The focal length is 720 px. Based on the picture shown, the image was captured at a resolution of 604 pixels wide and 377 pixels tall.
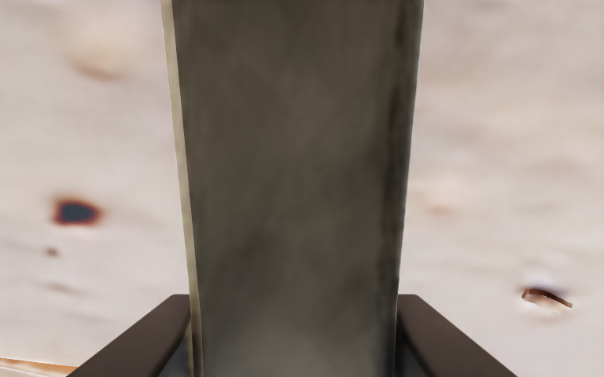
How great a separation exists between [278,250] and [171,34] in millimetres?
26

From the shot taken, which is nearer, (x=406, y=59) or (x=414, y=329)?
(x=406, y=59)

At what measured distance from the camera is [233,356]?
8.6 centimetres

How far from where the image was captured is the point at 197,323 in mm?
85

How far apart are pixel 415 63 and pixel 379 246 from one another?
2.1 centimetres

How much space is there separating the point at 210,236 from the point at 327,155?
1.6 cm

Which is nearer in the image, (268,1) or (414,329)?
(268,1)

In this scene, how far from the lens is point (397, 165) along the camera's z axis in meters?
0.07

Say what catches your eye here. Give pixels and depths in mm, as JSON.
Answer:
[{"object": "loose wood shaving", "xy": [558, 305], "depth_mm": 174}]

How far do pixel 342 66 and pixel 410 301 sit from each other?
42mm

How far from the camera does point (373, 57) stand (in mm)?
67

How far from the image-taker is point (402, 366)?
0.290 ft

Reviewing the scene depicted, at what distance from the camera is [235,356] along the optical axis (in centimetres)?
8.6

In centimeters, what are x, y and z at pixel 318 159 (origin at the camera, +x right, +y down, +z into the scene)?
(0.2, -0.3, 7.2)

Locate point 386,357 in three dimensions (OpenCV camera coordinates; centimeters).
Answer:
(1.0, 2.1, 8.8)

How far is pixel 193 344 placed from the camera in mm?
88

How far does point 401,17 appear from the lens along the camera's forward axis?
65mm
